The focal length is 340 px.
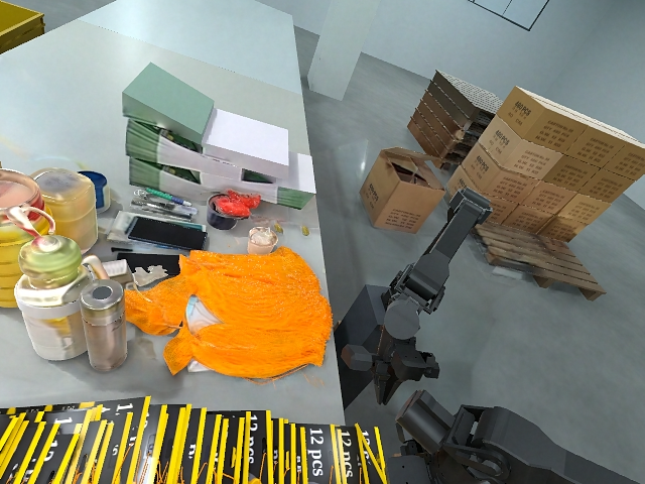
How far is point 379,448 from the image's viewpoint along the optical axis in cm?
64.7

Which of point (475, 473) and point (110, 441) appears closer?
point (475, 473)

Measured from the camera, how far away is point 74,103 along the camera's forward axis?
46.41 inches

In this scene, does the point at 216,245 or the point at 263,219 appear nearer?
the point at 216,245

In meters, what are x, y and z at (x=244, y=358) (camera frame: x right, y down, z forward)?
(-0.155, 0.232, 0.684)

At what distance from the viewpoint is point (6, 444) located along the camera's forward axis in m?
0.464

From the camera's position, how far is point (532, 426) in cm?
42.0

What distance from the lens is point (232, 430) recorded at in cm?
54.0

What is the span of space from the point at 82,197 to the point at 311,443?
644mm

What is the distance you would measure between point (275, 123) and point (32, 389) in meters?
1.358

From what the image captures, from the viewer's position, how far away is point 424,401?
0.469 meters

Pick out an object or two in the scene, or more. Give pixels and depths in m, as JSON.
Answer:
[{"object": "steel thermos flask", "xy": [101, 345], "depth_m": 0.562}, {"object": "black phone", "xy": [187, 236], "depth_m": 0.896}]

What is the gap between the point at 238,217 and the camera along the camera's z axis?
95.7cm

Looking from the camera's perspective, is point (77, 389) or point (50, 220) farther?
point (77, 389)

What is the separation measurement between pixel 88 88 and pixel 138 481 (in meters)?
1.363

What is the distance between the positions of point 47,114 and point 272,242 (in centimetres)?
84.2

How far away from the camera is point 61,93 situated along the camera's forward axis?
1.197 meters

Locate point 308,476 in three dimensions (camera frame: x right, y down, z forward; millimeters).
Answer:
(-22, 380, 557)
